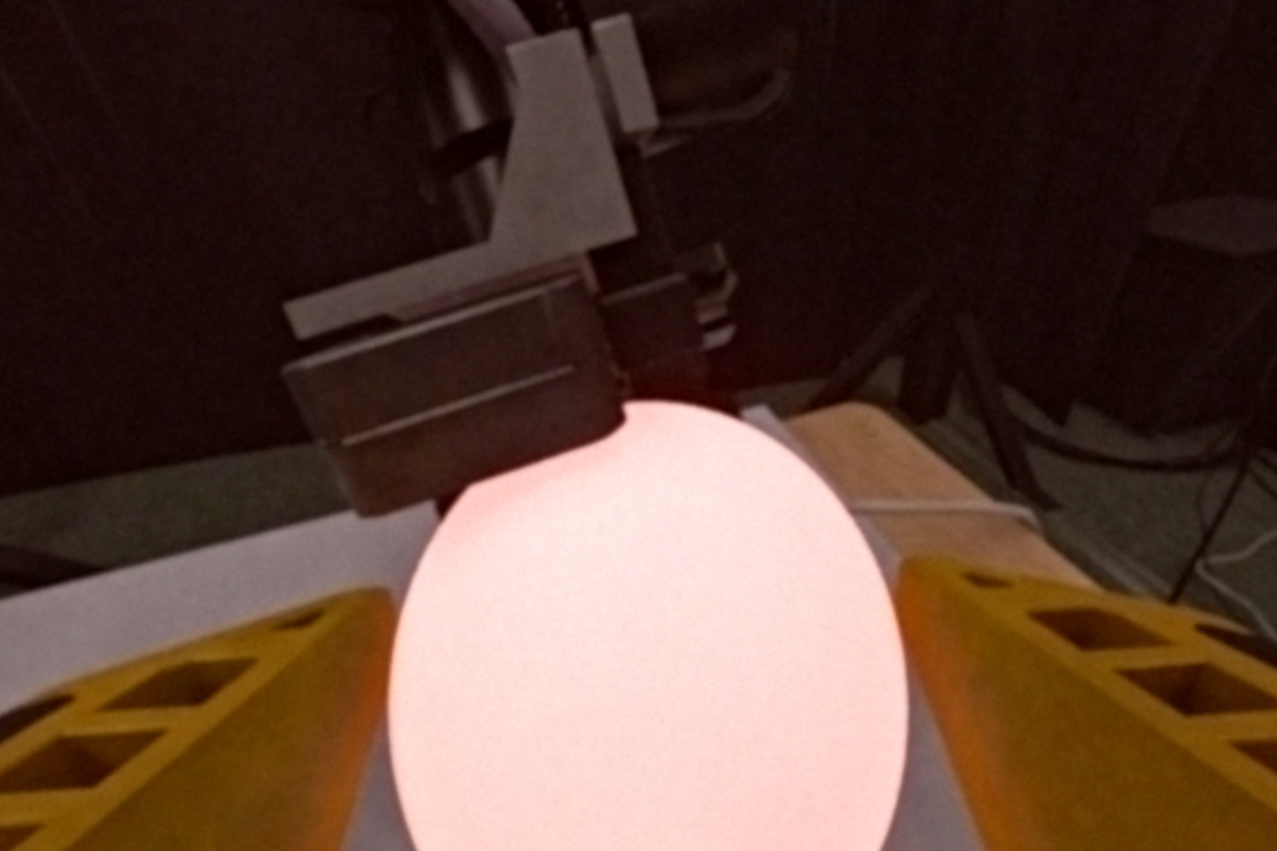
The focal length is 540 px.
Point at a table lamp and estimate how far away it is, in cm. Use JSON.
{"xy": [571, 768], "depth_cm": 5.4}
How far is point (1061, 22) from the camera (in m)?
1.15
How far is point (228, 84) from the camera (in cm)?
106.2
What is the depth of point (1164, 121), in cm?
100.2
